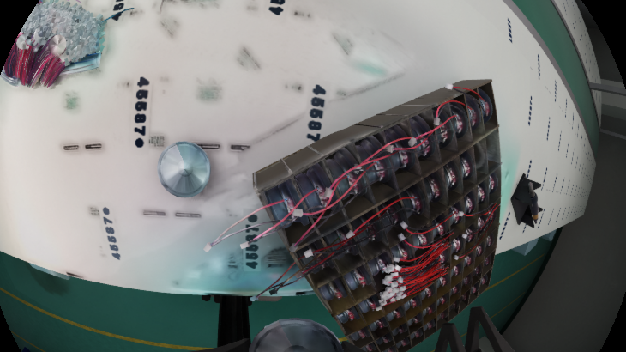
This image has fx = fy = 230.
> In the wrist view, how should the gripper be shifted to sit in line with the loudspeaker @ (405, 157)? A rough figure will do. Say it as you would aloud.
ten centimetres to the right, thirteen centimetres up
> What depth would a depth sensor at the camera report for the loudspeaker @ (405, 157)? A rough figure will do. Say it as you would aloud.
twenty-one centimetres
